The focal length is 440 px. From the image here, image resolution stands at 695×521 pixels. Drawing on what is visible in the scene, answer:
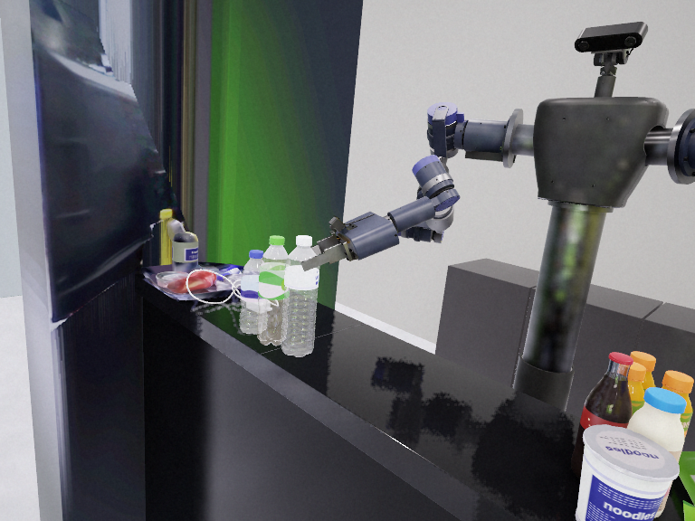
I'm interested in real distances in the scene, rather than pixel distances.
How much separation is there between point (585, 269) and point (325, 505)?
913 mm

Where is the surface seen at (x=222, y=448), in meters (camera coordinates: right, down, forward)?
(-0.307, 0.460, 1.088)

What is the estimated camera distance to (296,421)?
85.8 cm

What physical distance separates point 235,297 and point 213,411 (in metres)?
0.298

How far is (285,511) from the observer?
3.007 ft

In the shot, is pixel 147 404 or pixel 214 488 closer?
pixel 214 488

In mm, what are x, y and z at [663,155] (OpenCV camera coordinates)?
(761, -254, 1069)

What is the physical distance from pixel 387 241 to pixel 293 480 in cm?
51.2

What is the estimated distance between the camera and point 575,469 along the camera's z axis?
616mm

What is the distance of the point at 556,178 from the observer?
119.8 cm

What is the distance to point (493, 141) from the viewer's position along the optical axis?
4.377 feet

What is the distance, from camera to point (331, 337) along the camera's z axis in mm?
1010

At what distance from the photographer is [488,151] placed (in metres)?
1.368

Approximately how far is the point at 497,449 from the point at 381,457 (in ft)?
0.573

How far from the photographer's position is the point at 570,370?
1.322m

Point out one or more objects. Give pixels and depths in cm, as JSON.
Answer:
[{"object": "cream milk bottle", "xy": [650, 421], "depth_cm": 54.0}, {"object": "water bottle", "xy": [304, 284], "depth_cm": 83.5}]

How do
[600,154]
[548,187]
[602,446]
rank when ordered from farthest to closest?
1. [548,187]
2. [600,154]
3. [602,446]

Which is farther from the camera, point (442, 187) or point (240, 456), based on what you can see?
point (240, 456)
